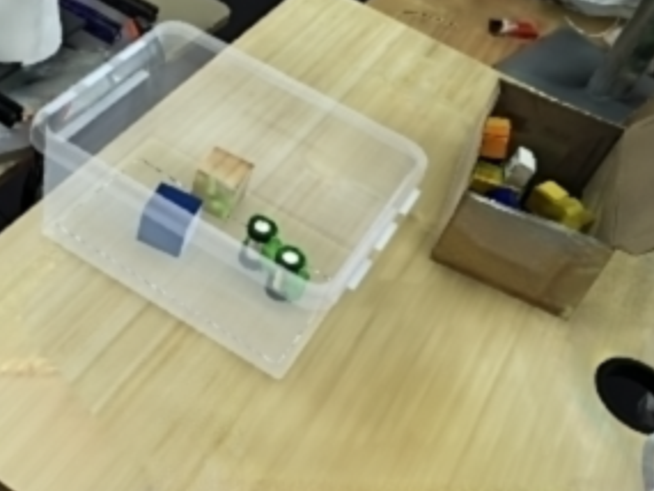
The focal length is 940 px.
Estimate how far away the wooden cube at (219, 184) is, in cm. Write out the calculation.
Real size ≈ 6.6 cm
Opposite edges: (206, 211), (234, 156)
Size in pixels = √((234 − 206)² + (211 − 156)²) = 62 px
Distance from the camera = focal length × real size / size in pixels = 940 × 6.6 / 62 = 100.1 cm
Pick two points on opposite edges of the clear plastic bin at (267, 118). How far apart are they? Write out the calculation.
Real size ≈ 32.1 cm
Opposite edges: (69, 89), (364, 272)
Size in pixels = √((364 − 69)² + (272 − 89)²) = 347 px
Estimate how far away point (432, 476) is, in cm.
83.7
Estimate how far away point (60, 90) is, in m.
1.113
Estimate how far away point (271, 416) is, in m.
0.846
